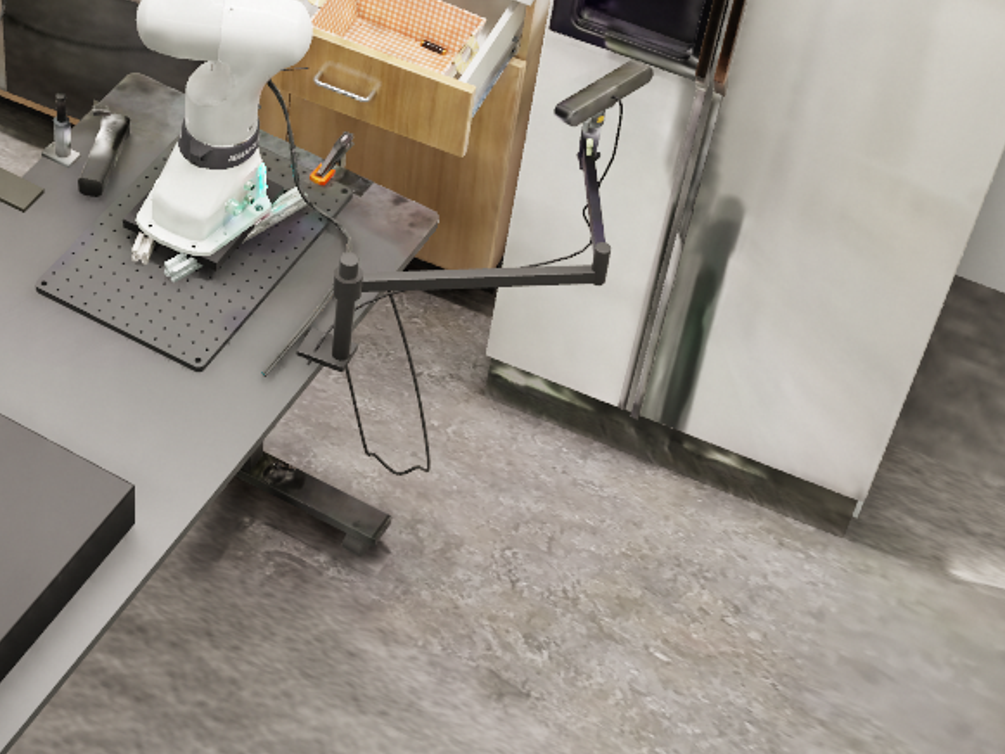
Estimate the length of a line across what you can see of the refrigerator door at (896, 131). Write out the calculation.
Physical span ≈ 46.0 cm
Edge pixels: (714, 86), (1001, 157)
Span in pixels = √((1001 − 714)² + (157 − 86)²) = 296 px
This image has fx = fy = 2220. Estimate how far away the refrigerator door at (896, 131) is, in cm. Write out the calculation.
Depth = focal length × physical span ÷ span in pixels = 2220 × 46.0 ÷ 296 = 345.0 cm
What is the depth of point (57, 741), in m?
3.77
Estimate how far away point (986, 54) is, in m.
3.35
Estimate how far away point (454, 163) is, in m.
4.23
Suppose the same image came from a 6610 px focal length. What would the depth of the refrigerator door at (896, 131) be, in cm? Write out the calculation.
Depth = focal length × physical span ÷ span in pixels = 6610 × 46.0 ÷ 296 = 1027.2 cm
